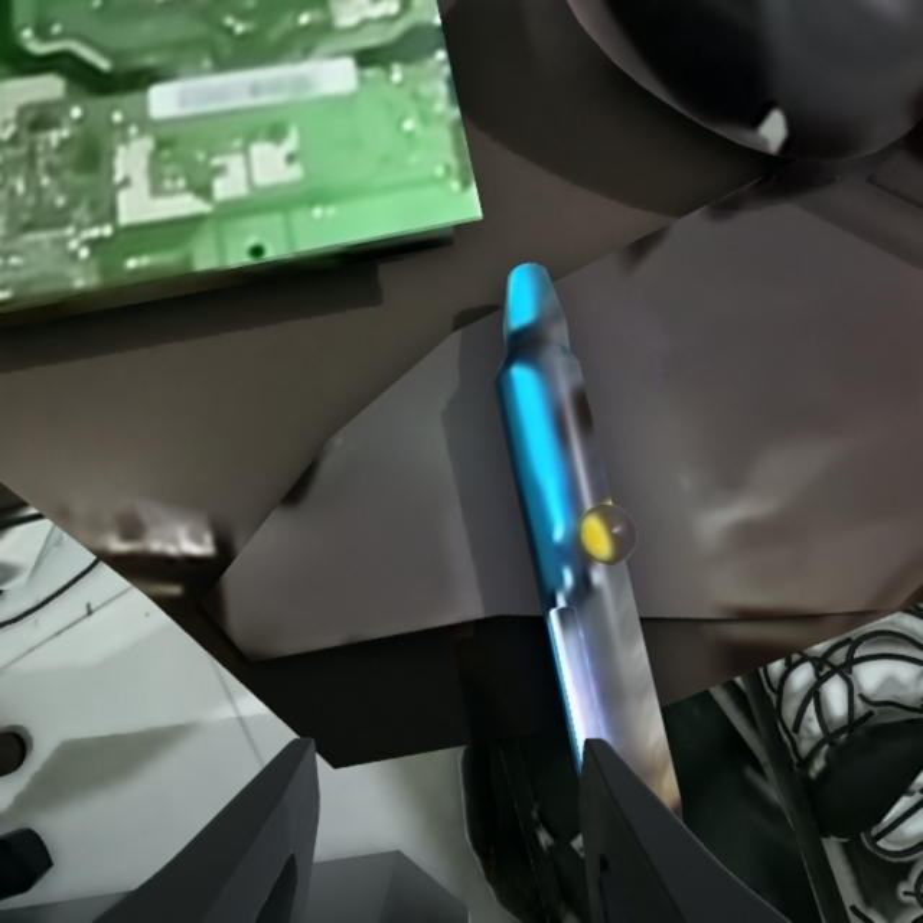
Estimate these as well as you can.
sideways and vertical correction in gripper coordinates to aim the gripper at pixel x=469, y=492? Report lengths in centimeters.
Go 0.4 centimeters right and 1.1 centimeters up.
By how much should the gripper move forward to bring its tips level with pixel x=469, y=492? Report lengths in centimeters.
Something like 7.9 centimeters.
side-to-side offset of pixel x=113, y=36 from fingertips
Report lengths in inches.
I'd say 3.4 inches left.
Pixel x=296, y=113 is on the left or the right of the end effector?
Pixel x=296, y=113? left.
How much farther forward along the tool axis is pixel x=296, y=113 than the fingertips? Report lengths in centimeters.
About 10.6 centimeters along the axis.
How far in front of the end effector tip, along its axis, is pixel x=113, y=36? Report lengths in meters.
I'd say 0.120 meters.
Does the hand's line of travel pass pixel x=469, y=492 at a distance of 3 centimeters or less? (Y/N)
Y.
